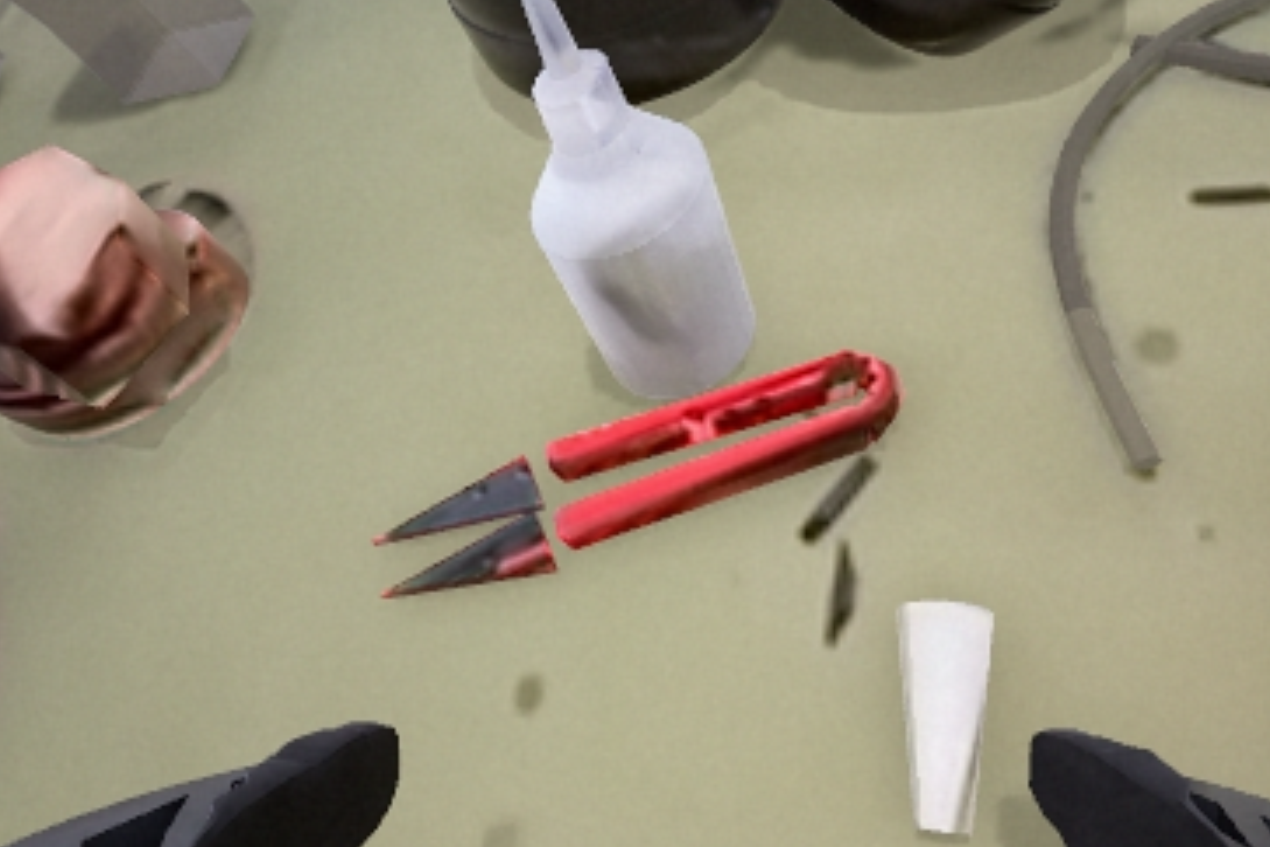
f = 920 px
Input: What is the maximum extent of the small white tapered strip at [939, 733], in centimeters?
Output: 3.4 cm
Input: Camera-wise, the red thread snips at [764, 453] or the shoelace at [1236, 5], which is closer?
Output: the red thread snips
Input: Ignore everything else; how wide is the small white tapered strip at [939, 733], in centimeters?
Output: 1.2 cm
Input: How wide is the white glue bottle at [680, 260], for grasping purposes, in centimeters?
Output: 3.3 cm
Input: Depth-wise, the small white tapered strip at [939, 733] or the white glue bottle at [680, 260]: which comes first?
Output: the small white tapered strip
